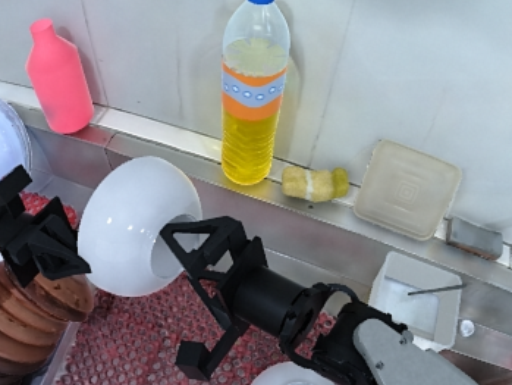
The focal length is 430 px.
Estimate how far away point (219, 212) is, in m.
0.788
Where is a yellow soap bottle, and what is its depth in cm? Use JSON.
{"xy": [251, 77], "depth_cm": 49.2}
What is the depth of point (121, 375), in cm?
71.2
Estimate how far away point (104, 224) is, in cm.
42.1
